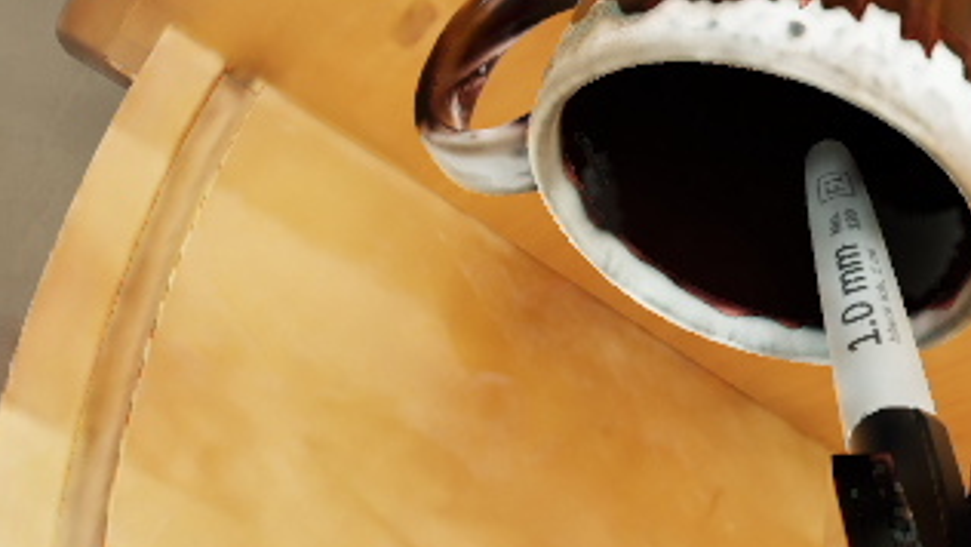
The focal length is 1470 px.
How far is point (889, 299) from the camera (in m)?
0.208
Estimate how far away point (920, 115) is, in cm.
19.0
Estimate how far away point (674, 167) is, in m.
0.256
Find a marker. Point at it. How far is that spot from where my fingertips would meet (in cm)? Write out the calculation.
Where the fingertips would meet: at (921, 534), depth ≈ 17.0 cm
Marker: at (831, 182), depth ≈ 24.1 cm
Ahead = object depth - fingertip depth = 24.1 - 17.0 = 7.1 cm
Right of the fingertips ≈ -0.2 cm
Down from the fingertips ≈ -4.8 cm
Straight-line distance = √(ahead² + right² + down²) = √(7.1² + (-0.2)² + (-4.8)²) = 8.6 cm
